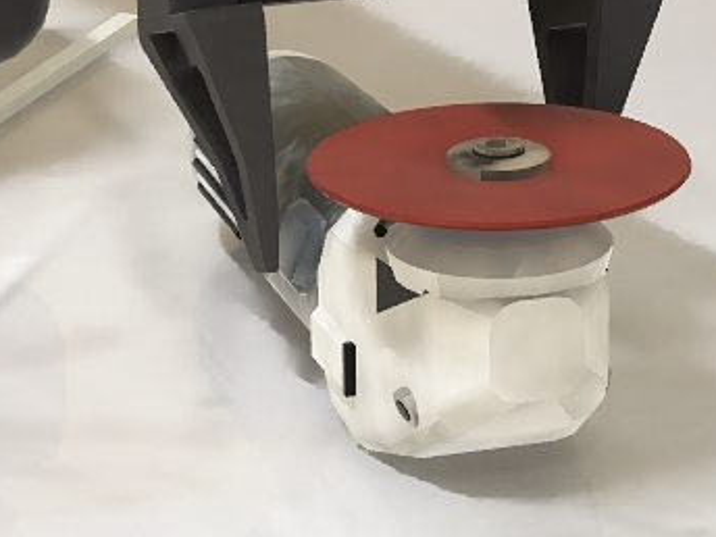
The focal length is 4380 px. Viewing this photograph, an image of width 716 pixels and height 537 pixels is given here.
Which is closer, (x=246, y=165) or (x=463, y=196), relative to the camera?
(x=463, y=196)

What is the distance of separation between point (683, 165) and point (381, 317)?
9.0cm

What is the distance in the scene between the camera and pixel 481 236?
1.13 metres

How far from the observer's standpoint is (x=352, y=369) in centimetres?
117.6

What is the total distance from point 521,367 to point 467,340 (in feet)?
0.05

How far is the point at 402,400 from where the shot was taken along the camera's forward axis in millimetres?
1146

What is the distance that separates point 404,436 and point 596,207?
0.09m

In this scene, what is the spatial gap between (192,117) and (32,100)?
269 mm

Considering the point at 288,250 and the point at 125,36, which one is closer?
the point at 288,250

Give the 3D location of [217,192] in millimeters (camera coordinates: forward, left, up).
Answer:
(1301, 42, 23)

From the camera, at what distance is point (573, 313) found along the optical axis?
1127mm

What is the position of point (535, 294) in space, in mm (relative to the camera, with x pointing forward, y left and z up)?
(1123, -46, -7)

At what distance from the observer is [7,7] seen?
4.490ft

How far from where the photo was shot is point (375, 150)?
1147 millimetres

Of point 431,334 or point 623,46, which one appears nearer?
point 431,334

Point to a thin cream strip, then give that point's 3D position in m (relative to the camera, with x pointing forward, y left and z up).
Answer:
(28, 86), at (1.480, 0.111, 0.062)

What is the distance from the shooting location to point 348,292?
46.17 inches

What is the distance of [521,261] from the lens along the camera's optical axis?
3.680ft
